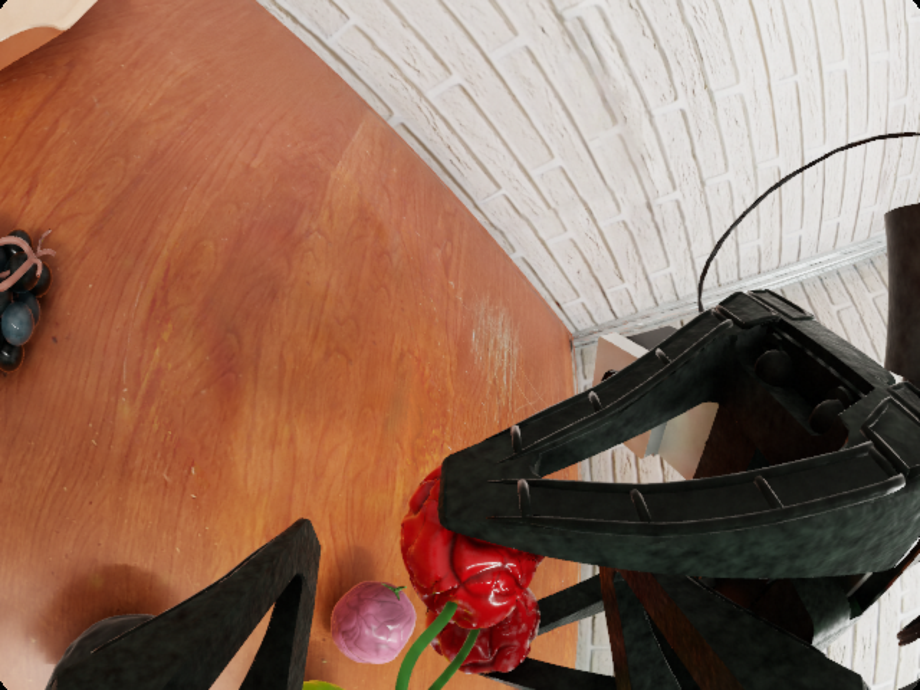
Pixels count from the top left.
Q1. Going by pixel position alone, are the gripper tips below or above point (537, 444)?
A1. Below

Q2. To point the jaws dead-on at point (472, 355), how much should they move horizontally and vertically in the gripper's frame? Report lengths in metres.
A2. 0.014 metres right and 0.121 metres down

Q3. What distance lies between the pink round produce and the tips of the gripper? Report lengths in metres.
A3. 0.160 metres

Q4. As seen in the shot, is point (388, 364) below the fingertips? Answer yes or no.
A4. No

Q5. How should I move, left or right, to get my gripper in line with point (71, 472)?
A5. Left

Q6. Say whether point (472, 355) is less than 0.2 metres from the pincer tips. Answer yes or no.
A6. No

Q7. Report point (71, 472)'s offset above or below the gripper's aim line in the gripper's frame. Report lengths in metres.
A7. 0.021 metres down

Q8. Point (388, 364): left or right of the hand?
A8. Left

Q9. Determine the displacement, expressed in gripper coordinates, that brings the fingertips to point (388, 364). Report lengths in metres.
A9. 0.062 metres left, 0.074 metres down and 0.235 metres forward

